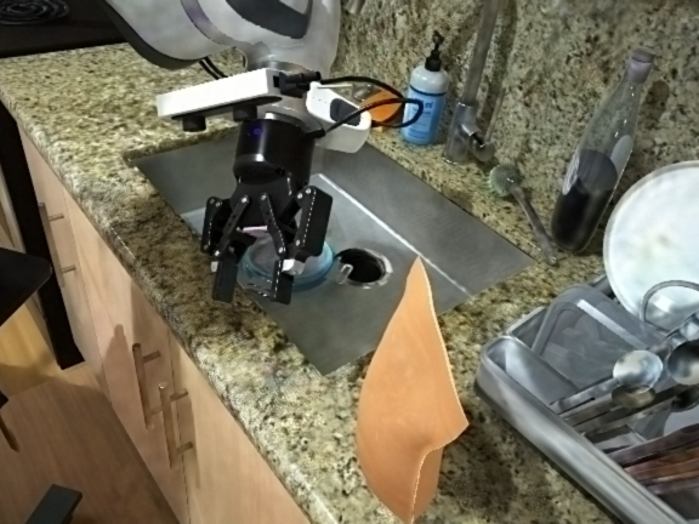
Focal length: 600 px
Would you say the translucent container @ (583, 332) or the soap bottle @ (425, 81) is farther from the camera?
The soap bottle
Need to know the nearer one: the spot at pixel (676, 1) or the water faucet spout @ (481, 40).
The spot at pixel (676, 1)
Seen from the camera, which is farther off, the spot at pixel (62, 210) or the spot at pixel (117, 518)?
The spot at pixel (117, 518)
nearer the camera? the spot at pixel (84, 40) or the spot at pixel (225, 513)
The spot at pixel (225, 513)
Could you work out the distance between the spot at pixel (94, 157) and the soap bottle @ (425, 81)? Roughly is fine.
0.53 meters
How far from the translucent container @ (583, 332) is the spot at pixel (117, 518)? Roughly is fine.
1.21 meters
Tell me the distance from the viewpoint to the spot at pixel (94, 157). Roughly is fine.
0.91 meters
